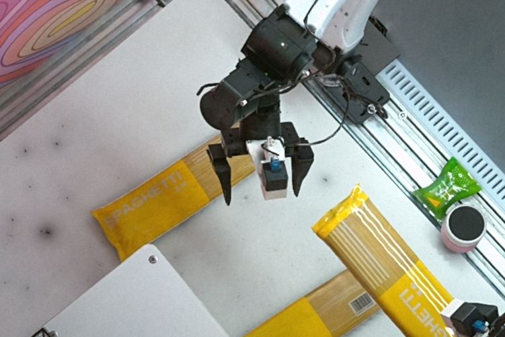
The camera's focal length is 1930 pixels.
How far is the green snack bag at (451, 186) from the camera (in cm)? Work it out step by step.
Actual size ≈ 8.6 cm
Edge pixels: (426, 209), (468, 172)
Size in the image = √((468 - 426)² + (209 - 172)²) = 56 px
Depth = focal length · actual size / size in the image = 1930 · 8.6 / 56 = 296.4 cm
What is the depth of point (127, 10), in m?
3.039
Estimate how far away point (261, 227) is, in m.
2.882
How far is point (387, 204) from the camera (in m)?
2.901
